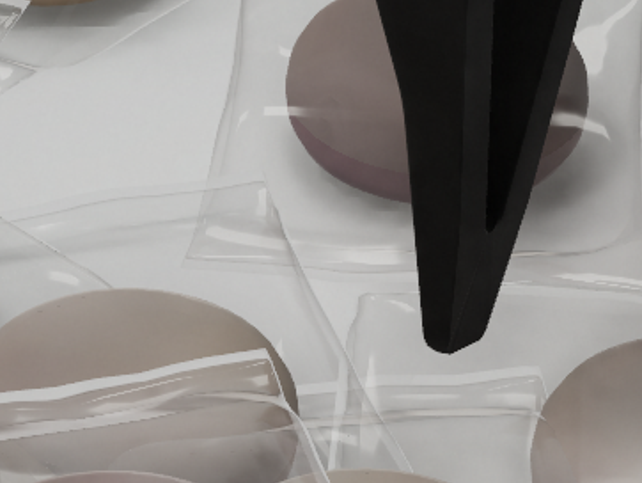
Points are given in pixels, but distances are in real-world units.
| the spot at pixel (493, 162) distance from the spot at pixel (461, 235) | 0.018 metres |
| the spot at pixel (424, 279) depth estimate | 0.491 metres |
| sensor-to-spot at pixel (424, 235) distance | 0.488 metres |
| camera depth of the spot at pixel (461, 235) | 0.487 metres |
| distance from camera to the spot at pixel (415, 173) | 0.484 metres |
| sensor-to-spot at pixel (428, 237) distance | 0.488 metres |
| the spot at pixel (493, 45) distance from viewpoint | 0.506 metres |
